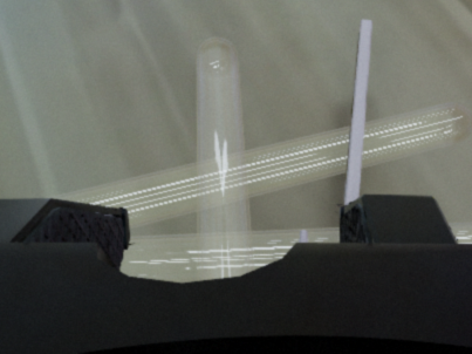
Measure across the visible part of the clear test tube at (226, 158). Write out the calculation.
True size: about 1.4 cm
Edges: (196, 159), (245, 158)
Apparent size = sqrt((245 - 196)^2 + (159 - 158)^2) = 49 px
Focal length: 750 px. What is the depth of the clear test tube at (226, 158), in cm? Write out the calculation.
Depth = focal length * true size / apparent size = 750 * 1.4 / 49 = 21.4 cm
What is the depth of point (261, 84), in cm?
26.8
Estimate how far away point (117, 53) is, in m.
0.279
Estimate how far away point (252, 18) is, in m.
0.293
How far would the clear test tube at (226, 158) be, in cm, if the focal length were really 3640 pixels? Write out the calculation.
Depth = focal length * true size / apparent size = 3640 * 1.4 / 49 = 104.0 cm
